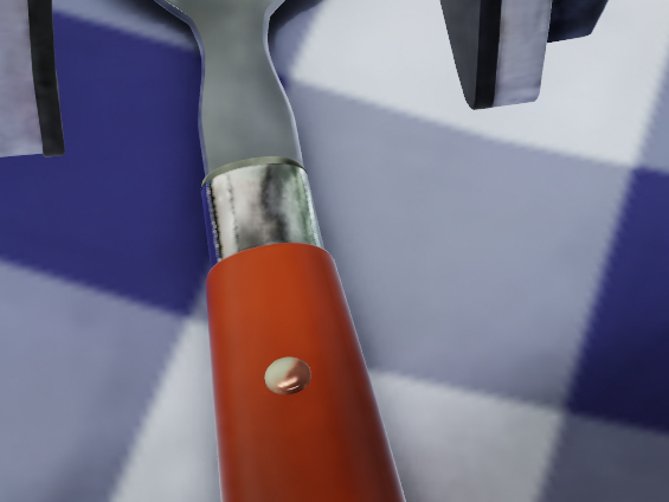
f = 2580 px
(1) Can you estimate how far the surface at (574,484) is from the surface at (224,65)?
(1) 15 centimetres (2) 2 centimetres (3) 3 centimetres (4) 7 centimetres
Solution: 4
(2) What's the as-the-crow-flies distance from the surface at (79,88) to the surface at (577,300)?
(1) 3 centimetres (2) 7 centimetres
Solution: 2
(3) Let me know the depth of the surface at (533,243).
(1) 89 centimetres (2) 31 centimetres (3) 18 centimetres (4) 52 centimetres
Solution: 2
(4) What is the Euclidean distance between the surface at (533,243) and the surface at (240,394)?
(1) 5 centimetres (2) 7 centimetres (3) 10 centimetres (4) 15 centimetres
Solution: 1
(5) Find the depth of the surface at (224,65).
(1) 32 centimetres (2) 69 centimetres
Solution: 1
